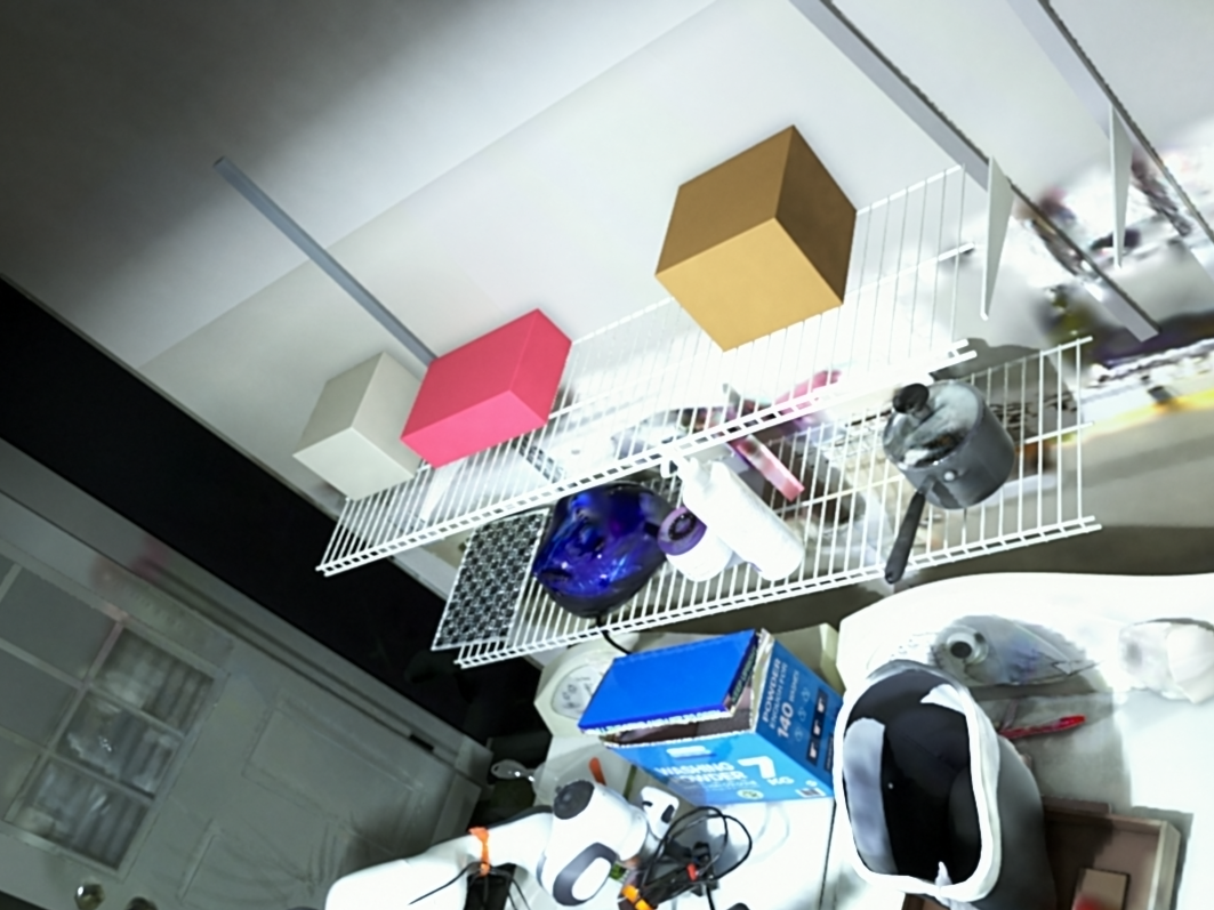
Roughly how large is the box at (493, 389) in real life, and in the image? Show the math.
True size ≈ 30.6 cm
Endpoints: (401, 436), (569, 352)
Size in pixels = √((569 - 401)² + (436 - 352)²) = 188 px
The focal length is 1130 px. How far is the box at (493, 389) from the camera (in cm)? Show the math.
Depth = focal length · true size / size in pixels = 1130 · 30.6 / 188 = 183.9 cm
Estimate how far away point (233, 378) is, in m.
2.125
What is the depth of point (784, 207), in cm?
131.7
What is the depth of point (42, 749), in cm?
270.1
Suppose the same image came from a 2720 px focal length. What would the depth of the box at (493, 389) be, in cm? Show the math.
Depth = focal length · true size / size in pixels = 2720 · 30.6 / 188 = 442.7 cm
